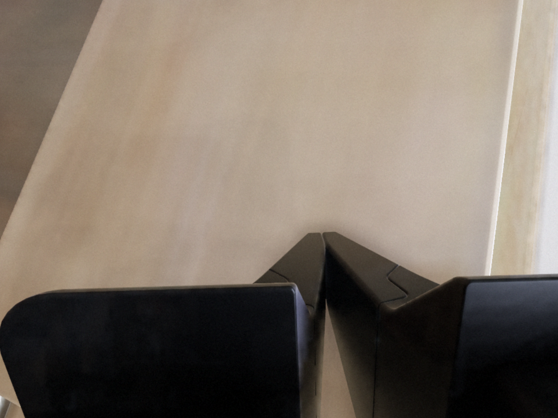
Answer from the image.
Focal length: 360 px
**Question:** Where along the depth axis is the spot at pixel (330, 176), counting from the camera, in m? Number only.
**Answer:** 0.12

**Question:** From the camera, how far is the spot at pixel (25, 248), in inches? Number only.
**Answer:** 6

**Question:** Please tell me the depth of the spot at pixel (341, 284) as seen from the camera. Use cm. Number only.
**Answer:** 8

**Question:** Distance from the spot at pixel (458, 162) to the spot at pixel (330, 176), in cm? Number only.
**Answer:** 4

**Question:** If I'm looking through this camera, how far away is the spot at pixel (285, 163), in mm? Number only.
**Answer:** 127

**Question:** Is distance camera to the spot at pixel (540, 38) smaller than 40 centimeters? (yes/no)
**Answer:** Yes.

